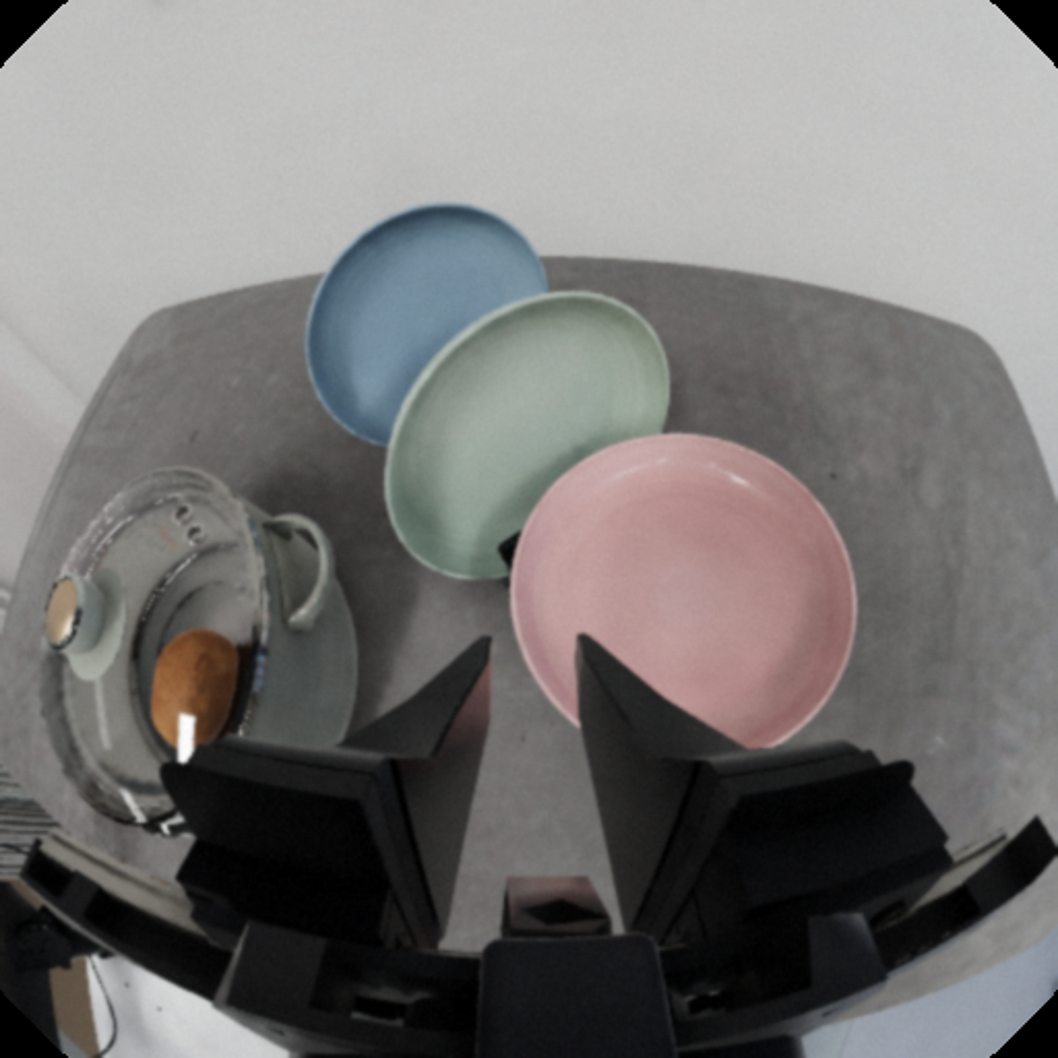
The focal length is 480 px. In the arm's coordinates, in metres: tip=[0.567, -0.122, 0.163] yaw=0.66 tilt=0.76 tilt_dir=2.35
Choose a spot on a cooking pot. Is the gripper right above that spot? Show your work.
Cooking pot: pixel (296, 647)
Where the gripper would land: (553, 690)
Gap right in the image ≈ -0.145 m
Gap up in the image ≈ 0.016 m
Image right, in the arm's axes = (cos(yaw), sin(yaw)) = (cos(0.66), sin(0.66)) = (0.790, 0.613)
Image up, in the arm's axes = (-sin(yaw), cos(yaw)) = (-0.613, 0.790)
Move = gap right × image right + gap up × image up = -0.145 × (0.790, 0.613) + 0.016 × (-0.613, 0.790) = (-0.124, -0.076) m
Target = tip + move = (0.567, -0.122) + (-0.124, -0.076) = (0.443, -0.198) m
Distance to move = √((-0.124)² + (-0.076)²) = 0.145 m
Lined up (within 0.02 m)? 0.145 ≥ 0.02, so no
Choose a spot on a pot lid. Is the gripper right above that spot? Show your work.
Pot lid: pixel (164, 656)
Where the gripper would land: (553, 690)
Gap right in the image ≈ -0.200 m
Gap up in the image ≈ -0.005 m, ignoring height (the point only appears above the landing spot because of the viewpoint)
Image right, in the arm's axes = (cos(yaw), sin(yaw)) = (cos(0.66), sin(0.66)) = (0.790, 0.613)
Image up, in the arm's axes = (-sin(yaw), cos(yaw)) = (-0.613, 0.790)
Move = gap right × image right + gap up × image up = -0.200 × (0.790, 0.613) + (-0.005) × (-0.613, 0.790) = (-0.155, -0.127) m
Target = tip + move = (0.567, -0.122) + (-0.155, -0.127) = (0.412, -0.249) m
Distance to move = √((-0.155)² + (-0.127)²) = 0.200 m
Lined up (within 0.02 m)? 0.200 ≥ 0.02, so no
